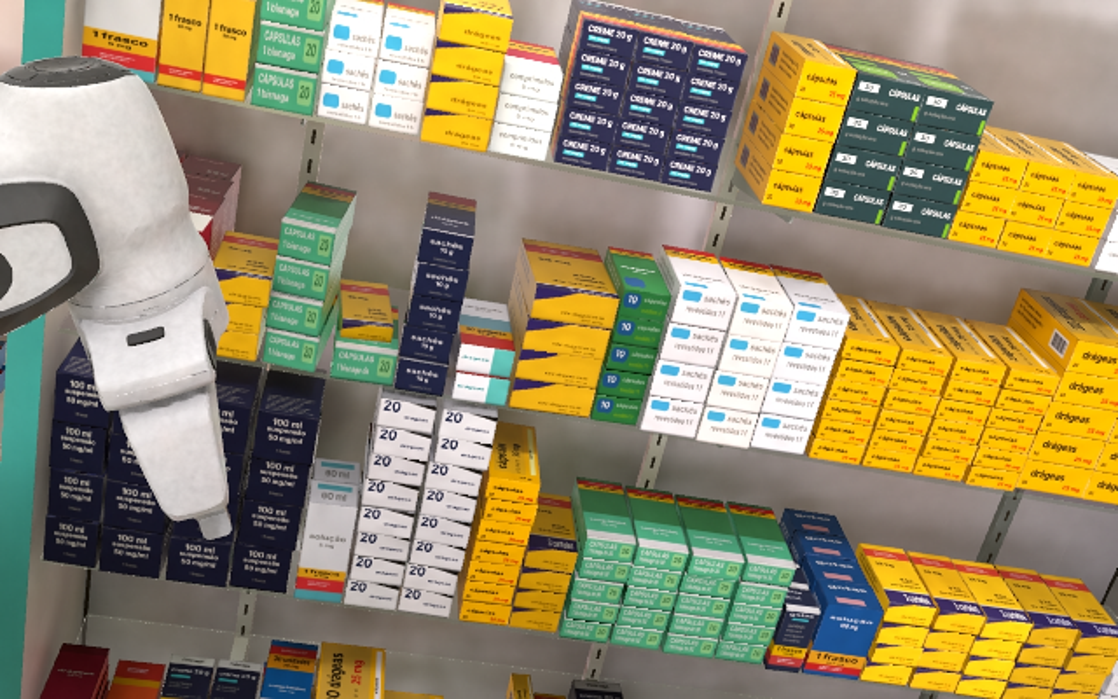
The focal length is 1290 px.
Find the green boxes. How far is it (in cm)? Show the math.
Position in the image: (292, 338)
Opposite edges: (291, 368), (323, 183)
Size in pixels = √((323 - 291)² + (368 - 183)²) = 188 px
Actual size ≈ 18.9 cm
Depth = focal length · actual size / size in pixels = 1290 · 18.9 / 188 = 129.7 cm
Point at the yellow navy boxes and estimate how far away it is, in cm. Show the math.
Position in the image: (556, 346)
Opposite edges: (546, 412), (572, 246)
Size in pixels = √((572 - 546)² + (412 - 246)²) = 168 px
Actual size ≈ 17.7 cm
Depth = focal length · actual size / size in pixels = 1290 · 17.7 / 168 = 135.9 cm
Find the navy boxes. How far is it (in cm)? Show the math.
Position in the image: (456, 238)
Opposite edges: (419, 393), (455, 195)
Size in pixels = √((455 - 419)² + (393 - 195)²) = 201 px
Actual size ≈ 19.7 cm
Depth = focal length · actual size / size in pixels = 1290 · 19.7 / 201 = 126.4 cm
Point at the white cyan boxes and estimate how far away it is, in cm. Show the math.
Position in the image: (395, 91)
Opposite edges: (377, 64), (427, 72)
Size in pixels = √((427 - 377)² + (72 - 64)²) = 51 px
Actual size ≈ 4.4 cm
Depth = focal length · actual size / size in pixels = 1290 · 4.4 / 51 = 111.3 cm
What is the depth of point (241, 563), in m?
1.31
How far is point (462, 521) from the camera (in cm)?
130.4
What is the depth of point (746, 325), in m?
1.24
